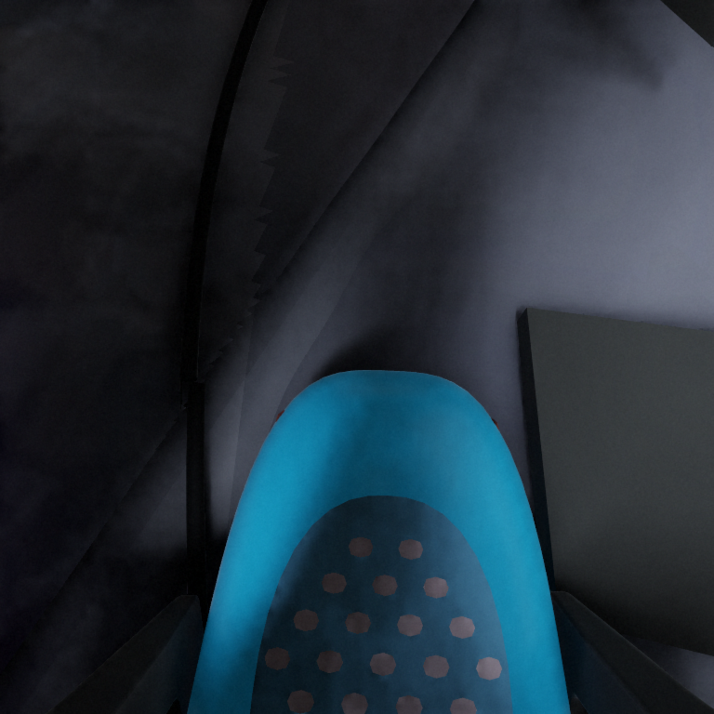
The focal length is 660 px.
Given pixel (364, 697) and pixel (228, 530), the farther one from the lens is pixel (228, 530).
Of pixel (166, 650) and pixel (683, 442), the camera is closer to pixel (166, 650).
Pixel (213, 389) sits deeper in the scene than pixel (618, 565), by 0.047m.
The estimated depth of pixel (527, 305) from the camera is 0.142m.
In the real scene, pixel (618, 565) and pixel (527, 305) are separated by 0.057m, point to point.
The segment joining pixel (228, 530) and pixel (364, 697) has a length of 0.068m.
